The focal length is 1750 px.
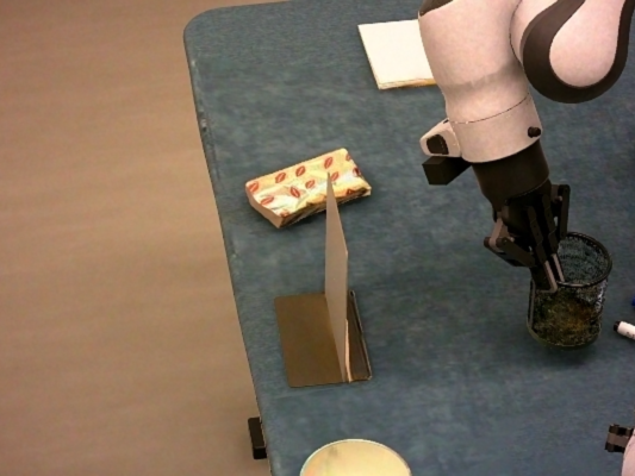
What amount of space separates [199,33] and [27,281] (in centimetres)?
87.1

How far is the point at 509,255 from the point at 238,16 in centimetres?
79.7

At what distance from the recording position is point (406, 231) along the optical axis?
212.2 centimetres

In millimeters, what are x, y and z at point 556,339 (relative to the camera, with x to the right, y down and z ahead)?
(263, 112, 1919)

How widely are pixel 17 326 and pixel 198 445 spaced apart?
0.430m

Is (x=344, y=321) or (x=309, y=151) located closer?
(x=344, y=321)

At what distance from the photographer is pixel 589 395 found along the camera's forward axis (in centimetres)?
191.8

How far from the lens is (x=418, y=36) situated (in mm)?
2424

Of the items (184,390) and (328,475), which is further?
(184,390)

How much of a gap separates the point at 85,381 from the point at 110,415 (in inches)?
3.67

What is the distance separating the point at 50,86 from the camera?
3589 mm

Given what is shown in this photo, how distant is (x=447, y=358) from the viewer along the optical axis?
1.959 metres

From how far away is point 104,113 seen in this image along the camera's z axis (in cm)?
352.1

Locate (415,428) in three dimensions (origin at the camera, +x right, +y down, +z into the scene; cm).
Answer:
(10.5, 20.5, 187.8)

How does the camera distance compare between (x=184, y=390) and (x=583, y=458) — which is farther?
(x=184, y=390)

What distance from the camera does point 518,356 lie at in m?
1.963

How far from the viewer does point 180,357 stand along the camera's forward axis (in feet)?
9.847
